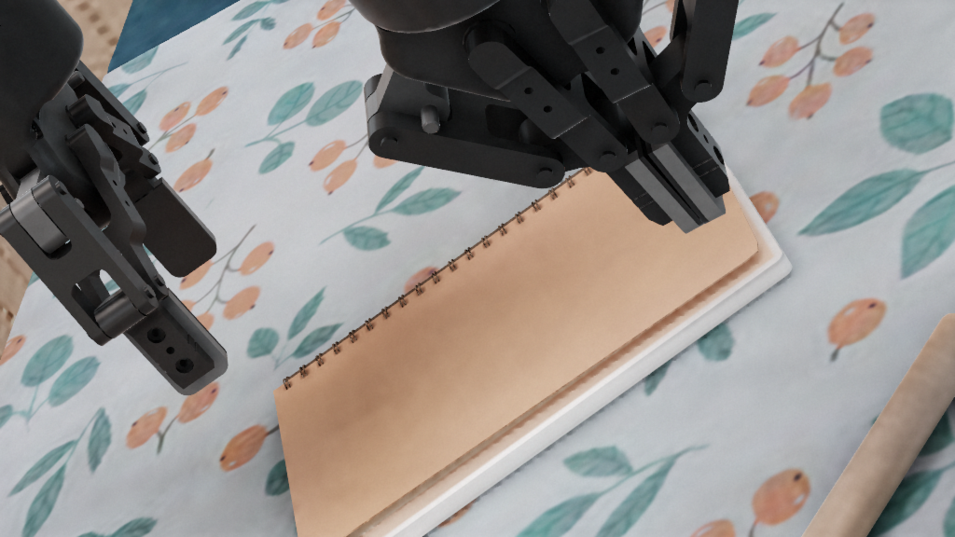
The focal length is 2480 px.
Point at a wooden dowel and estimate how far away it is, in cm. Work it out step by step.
Location: (933, 392)
Endpoints: (874, 423), (919, 451)
Span in pixels = √((919 − 874)² + (451 − 423)²) = 53 px
True span ≈ 1.6 cm
Distance = focal length × true span ÷ span in pixels = 2480 × 1.6 ÷ 53 = 74.9 cm
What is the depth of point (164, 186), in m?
0.959
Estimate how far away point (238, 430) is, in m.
1.049
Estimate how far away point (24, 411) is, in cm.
119.0
